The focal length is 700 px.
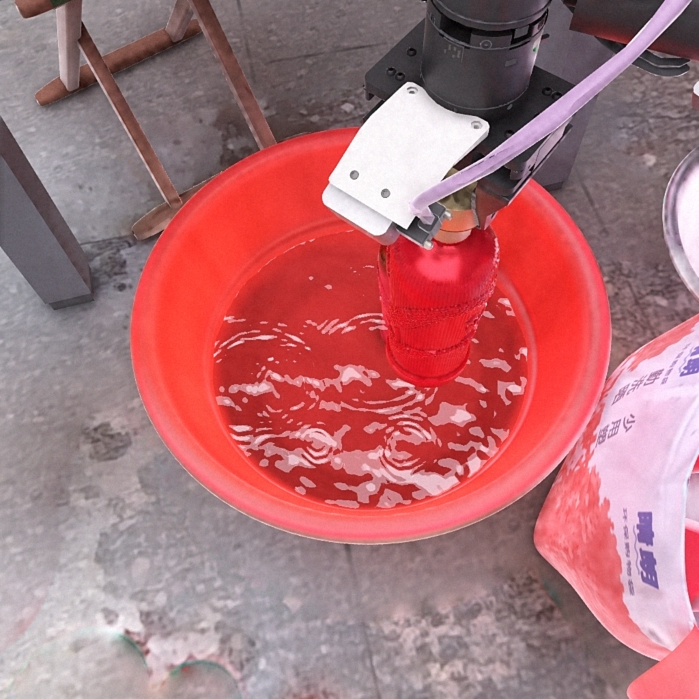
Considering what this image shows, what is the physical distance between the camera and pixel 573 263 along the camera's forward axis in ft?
2.248

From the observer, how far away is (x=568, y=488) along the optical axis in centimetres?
64.9

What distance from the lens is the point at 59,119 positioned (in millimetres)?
1019

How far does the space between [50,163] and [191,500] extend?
54.3cm

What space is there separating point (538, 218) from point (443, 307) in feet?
0.887

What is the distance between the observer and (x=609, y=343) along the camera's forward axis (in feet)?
2.089

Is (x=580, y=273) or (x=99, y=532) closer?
(x=580, y=273)

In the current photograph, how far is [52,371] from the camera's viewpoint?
2.694ft

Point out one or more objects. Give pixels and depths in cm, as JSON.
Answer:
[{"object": "wooden stool", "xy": [97, 72], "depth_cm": 83.3}, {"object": "red bottle", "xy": [420, 304], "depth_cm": 51.1}]

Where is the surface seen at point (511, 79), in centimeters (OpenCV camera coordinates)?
(7.9, -13.1, 34.1)

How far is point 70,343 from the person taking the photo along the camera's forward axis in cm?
83.9

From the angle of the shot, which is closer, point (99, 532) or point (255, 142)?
point (99, 532)

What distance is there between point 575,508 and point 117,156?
0.759 m

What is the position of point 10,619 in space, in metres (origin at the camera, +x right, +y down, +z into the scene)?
(-0.334, 0.266, 0.691)

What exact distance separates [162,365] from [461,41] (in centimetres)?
43.3

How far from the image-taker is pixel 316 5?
1126mm

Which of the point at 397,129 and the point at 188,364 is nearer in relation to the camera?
the point at 397,129

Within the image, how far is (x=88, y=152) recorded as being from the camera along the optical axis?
98.6 centimetres
